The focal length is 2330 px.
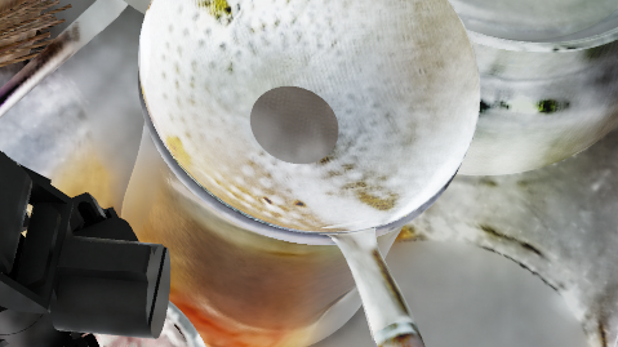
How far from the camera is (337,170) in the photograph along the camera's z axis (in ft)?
5.277

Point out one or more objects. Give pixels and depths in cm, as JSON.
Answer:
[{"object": "perforated skimmer", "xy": [212, 50], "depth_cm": 162.0}]

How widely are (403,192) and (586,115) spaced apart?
0.278 metres

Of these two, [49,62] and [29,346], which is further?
[49,62]

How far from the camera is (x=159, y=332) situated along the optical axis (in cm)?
139.6

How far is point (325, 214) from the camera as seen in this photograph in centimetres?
156.7

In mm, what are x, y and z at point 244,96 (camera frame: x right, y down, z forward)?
(-45, -54, 1625)

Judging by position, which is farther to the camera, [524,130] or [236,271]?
[524,130]

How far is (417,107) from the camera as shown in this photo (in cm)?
162.6

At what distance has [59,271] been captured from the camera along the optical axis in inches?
53.80

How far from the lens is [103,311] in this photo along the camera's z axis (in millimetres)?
1369

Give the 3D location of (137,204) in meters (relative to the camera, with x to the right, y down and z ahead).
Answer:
(-0.125, 0.022, 1.693)

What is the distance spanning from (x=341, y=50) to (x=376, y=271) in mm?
203

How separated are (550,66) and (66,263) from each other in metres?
0.533

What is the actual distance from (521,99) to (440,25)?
16.7 centimetres

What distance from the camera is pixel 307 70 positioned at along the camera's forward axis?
164.5 cm

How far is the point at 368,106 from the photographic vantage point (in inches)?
64.44

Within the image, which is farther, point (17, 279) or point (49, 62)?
point (49, 62)
